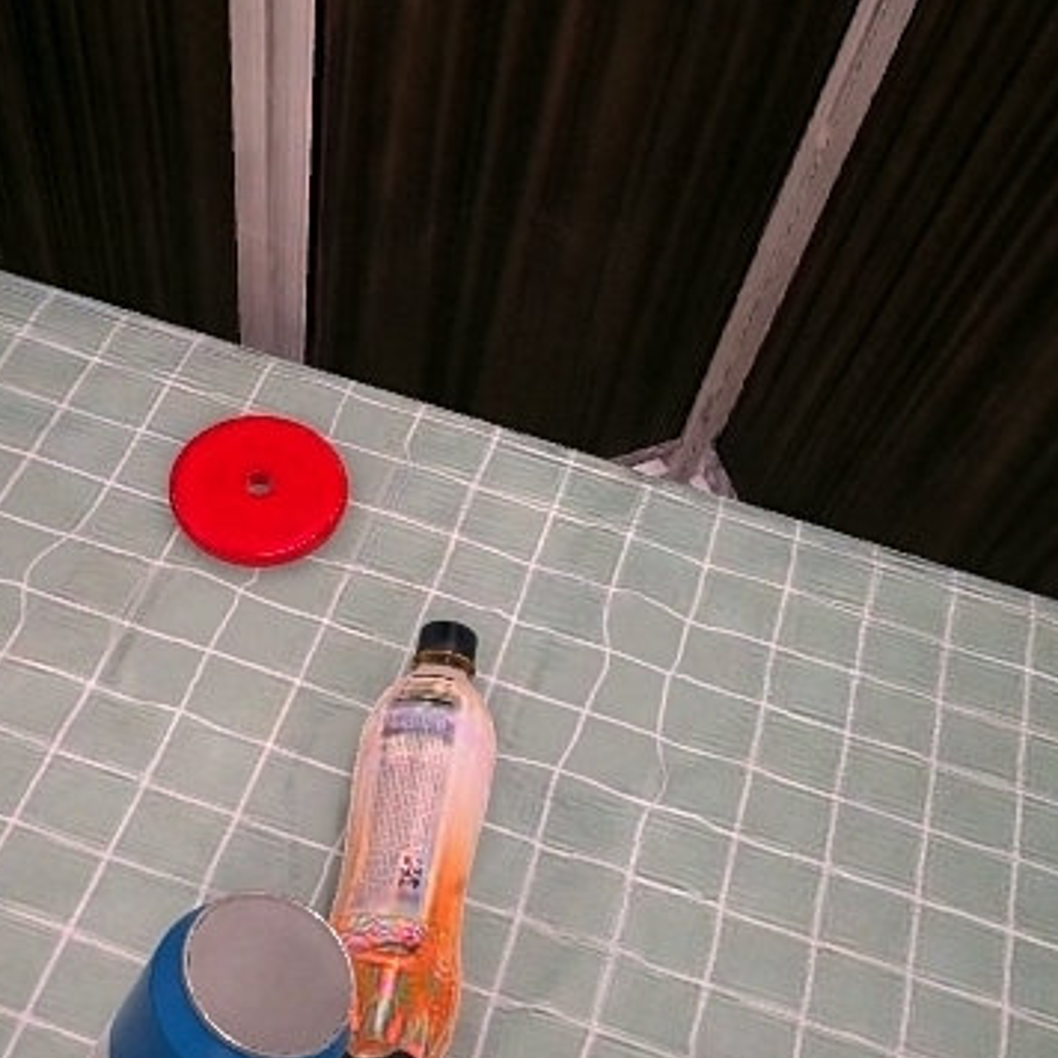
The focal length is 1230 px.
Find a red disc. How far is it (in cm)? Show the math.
Pixel: (254, 441)
Edge pixels: (169, 491), (346, 491)
Apparent span = 346 − 169 = 177 px
Actual span ≈ 9.6 cm
Distance from the camera = focal length × actual span ÷ apparent span = 1230 × 9.6 ÷ 177 = 66.7 cm
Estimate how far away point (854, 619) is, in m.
0.703
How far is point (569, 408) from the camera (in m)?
1.280
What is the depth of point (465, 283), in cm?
102.6
